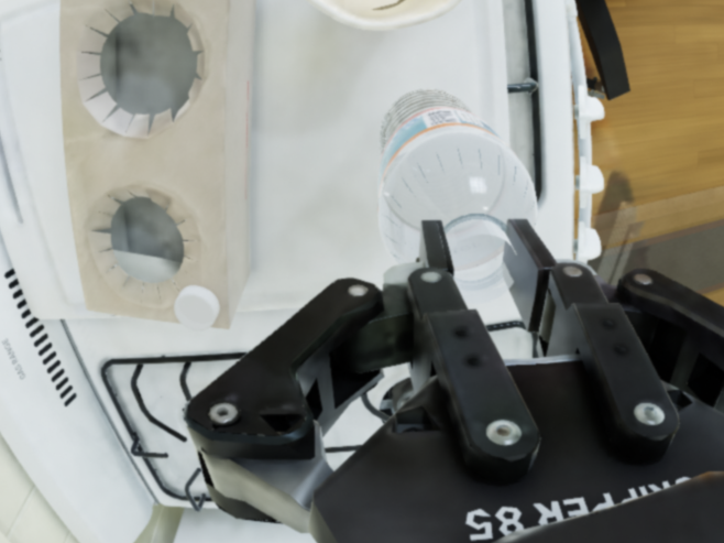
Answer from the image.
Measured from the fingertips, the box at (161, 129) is 19.1cm away.
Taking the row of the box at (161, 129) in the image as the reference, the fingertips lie below it.
